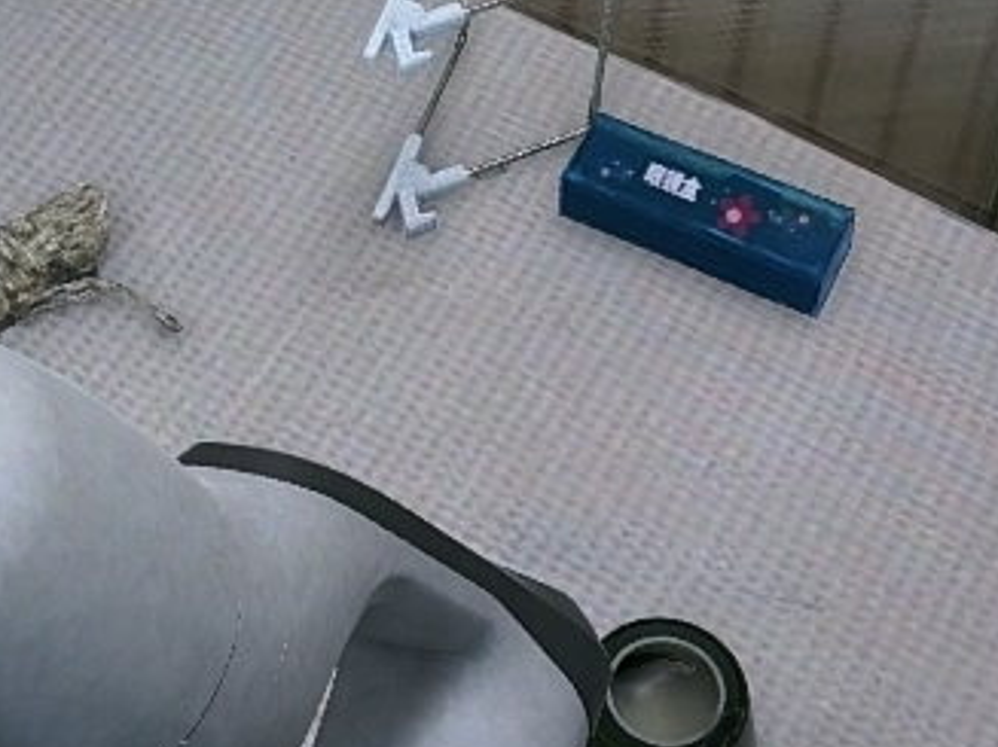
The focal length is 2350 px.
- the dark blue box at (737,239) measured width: 0.07m
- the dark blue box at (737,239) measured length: 0.17m
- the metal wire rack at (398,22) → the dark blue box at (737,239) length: 0.24m
